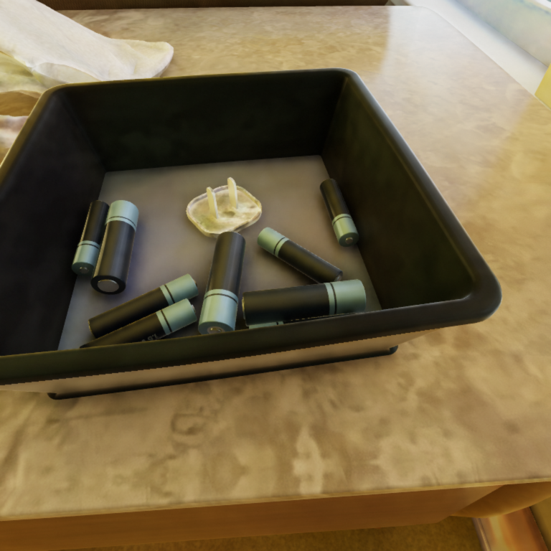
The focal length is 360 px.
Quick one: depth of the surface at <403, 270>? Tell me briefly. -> The surface at <403, 270> lies at roughly 0.14 meters from the camera.
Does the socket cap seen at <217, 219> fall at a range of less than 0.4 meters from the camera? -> Yes.
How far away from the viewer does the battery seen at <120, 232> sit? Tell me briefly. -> From where the picture was taken, the battery seen at <120, 232> is about 0.17 meters away.
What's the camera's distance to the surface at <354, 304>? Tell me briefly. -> The distance from the camera to the surface at <354, 304> is 0.14 meters.
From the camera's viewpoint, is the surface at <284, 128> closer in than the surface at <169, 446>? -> No.
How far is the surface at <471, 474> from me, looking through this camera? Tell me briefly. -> From the viewpoint of this photo, the surface at <471, 474> is 0.12 meters away.
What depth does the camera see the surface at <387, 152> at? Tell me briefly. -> In camera coordinates, the surface at <387, 152> has a depth of 0.16 meters.
